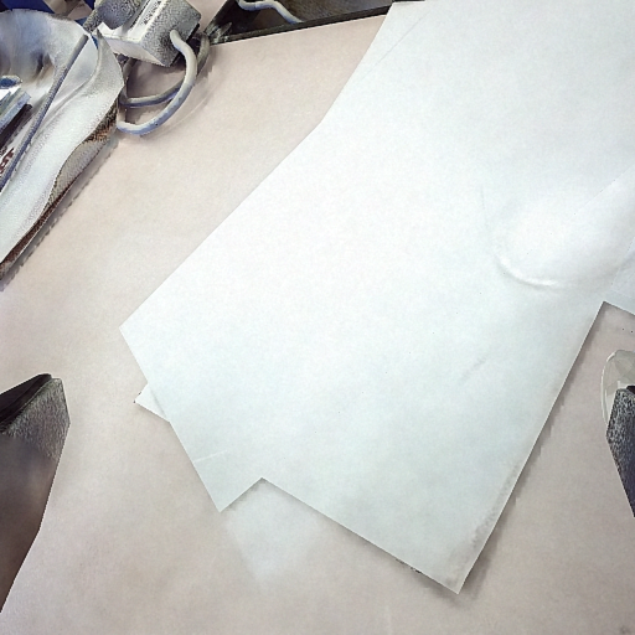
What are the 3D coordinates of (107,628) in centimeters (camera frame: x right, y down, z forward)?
(-9.0, 13.3, 28.6)

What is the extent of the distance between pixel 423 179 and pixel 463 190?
1.05 inches

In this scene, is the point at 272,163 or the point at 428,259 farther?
the point at 272,163

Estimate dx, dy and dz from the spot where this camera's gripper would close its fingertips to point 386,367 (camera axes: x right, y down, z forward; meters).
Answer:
(0.024, 0.006, 0.166)

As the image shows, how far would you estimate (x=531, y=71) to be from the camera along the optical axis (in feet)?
1.064

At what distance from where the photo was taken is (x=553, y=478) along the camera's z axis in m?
0.214

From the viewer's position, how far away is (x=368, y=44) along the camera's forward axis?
0.433 metres

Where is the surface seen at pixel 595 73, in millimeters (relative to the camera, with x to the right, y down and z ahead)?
(124, -109, 299)

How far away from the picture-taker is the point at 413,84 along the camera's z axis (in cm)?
37.5

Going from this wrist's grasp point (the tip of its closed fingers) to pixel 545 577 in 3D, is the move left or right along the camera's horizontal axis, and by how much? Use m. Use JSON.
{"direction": "right", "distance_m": 0.064}

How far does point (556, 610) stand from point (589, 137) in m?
0.188

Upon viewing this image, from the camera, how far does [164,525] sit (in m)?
0.300

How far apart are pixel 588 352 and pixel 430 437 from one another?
0.204 ft

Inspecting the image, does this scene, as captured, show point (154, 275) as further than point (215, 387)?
Yes

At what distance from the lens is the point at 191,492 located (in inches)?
11.87

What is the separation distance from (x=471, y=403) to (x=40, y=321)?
351 mm

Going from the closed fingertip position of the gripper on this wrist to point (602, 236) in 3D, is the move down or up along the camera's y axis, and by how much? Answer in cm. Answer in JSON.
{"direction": "up", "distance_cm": 4.4}

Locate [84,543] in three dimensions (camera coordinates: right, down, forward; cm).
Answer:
(-11.2, 10.9, 32.3)

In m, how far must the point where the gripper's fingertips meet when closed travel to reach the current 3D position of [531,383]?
0.144

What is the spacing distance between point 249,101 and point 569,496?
14.66 inches

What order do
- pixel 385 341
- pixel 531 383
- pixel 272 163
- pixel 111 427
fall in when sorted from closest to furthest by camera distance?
pixel 531 383
pixel 385 341
pixel 111 427
pixel 272 163

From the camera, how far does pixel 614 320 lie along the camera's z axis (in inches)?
9.11

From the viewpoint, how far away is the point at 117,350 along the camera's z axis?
40.2 centimetres

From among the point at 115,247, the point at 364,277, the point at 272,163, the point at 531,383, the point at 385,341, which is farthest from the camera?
the point at 115,247

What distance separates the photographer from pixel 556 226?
26.5 centimetres

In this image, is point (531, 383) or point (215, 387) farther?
point (215, 387)

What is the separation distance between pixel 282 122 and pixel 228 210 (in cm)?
7.3
